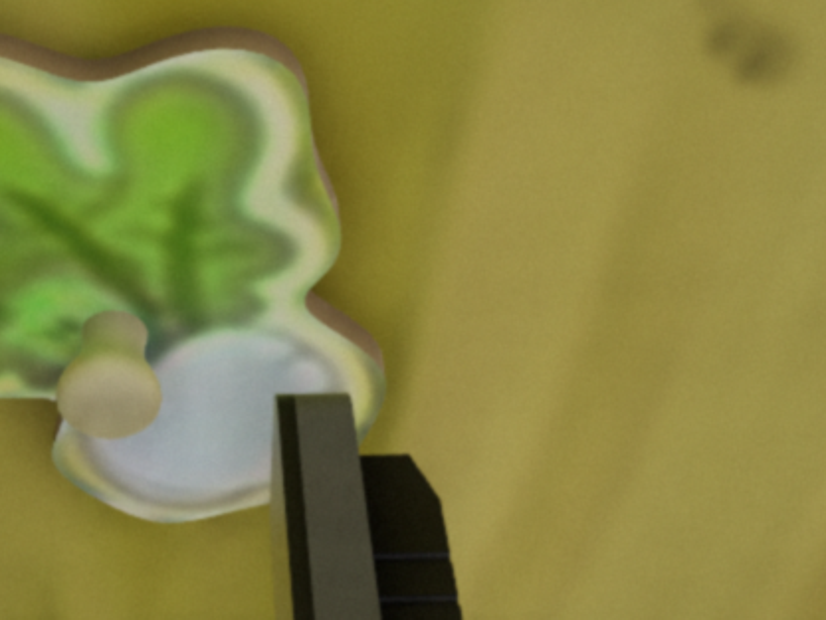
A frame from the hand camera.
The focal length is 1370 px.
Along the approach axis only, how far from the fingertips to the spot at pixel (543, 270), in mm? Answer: 30 mm.
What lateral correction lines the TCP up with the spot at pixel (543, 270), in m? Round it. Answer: Right: 0.05 m.
